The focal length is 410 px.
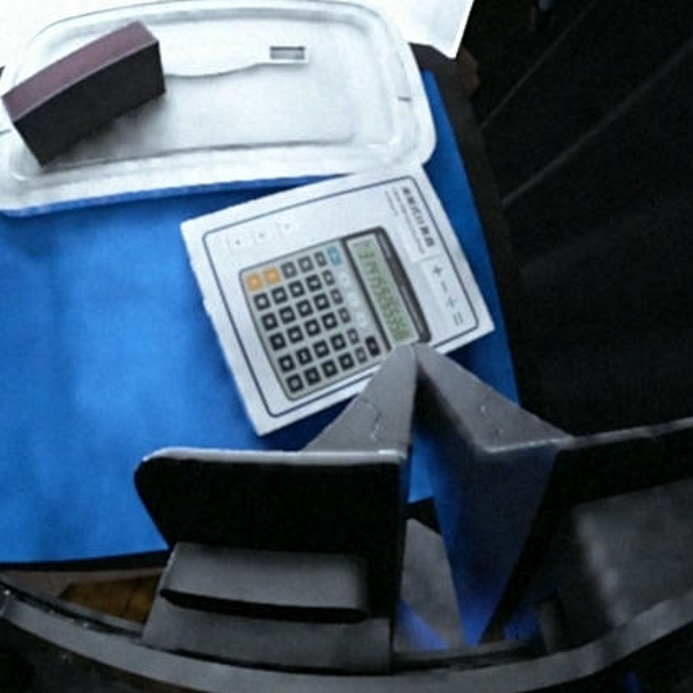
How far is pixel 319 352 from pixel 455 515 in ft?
0.59

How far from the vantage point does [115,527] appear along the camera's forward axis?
0.23 meters

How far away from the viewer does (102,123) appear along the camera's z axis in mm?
249

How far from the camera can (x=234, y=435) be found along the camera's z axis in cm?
26.3

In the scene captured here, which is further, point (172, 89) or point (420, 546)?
point (420, 546)

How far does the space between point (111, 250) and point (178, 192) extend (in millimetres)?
64

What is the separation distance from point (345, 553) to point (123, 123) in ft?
1.12

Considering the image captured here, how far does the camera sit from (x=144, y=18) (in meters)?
0.27

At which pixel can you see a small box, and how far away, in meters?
(46, 128), 0.209 meters

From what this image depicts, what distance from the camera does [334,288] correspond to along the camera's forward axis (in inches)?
9.94

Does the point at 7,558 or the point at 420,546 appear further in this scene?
the point at 420,546

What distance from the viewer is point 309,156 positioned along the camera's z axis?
28.5 centimetres

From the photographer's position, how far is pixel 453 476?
7.1 cm

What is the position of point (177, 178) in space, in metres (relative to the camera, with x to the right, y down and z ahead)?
(-0.118, -0.114, 0.252)

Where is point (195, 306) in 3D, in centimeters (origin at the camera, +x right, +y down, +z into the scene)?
(-10.3, -2.6, 26.6)

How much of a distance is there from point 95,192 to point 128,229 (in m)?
0.04

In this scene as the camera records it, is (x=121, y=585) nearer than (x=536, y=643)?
No

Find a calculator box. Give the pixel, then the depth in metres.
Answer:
(257, 265), 0.242 metres

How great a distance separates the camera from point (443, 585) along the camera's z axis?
477mm
